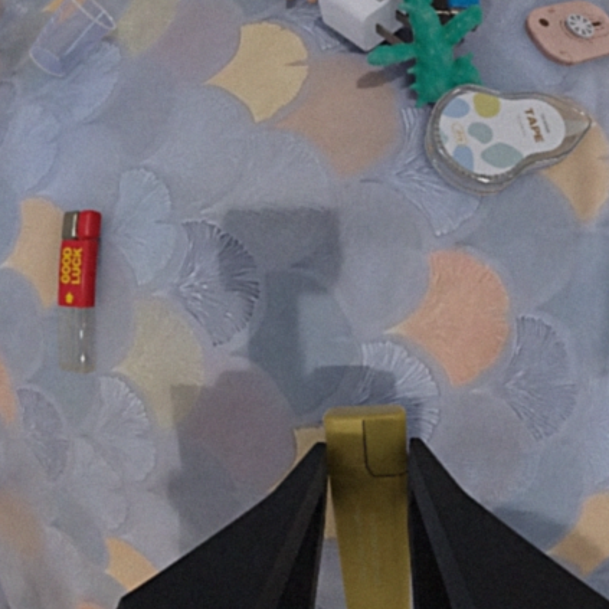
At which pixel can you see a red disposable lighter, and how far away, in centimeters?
(74, 333), 17.0 centimeters

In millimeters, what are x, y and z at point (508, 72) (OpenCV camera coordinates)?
(85, -106, 136)

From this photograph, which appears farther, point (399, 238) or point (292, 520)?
point (399, 238)

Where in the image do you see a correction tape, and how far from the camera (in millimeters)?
(530,140), 122 millimeters

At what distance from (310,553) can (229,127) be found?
16.6cm

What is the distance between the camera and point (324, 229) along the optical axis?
15.3cm

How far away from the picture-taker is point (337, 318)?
15.5 centimetres

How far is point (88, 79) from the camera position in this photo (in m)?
0.175

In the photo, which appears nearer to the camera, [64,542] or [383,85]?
[383,85]

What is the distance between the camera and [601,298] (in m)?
0.131

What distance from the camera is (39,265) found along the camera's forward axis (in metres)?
0.181

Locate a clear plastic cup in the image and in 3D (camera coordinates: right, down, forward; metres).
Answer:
[75, 28], at (-0.129, -0.146, 0.150)

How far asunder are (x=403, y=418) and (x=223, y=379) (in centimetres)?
9.0

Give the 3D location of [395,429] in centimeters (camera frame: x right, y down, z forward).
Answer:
(2.4, 3.4, 9.9)

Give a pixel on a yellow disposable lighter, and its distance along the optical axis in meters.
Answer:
[360, 514], 0.102 meters

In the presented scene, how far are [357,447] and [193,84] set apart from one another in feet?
0.569

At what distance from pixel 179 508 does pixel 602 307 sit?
22.3 centimetres

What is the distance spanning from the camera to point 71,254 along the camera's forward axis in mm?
168

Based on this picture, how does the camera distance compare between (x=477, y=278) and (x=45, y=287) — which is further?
(x=45, y=287)

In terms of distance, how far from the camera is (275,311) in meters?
0.161

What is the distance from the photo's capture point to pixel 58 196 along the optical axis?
0.177 meters
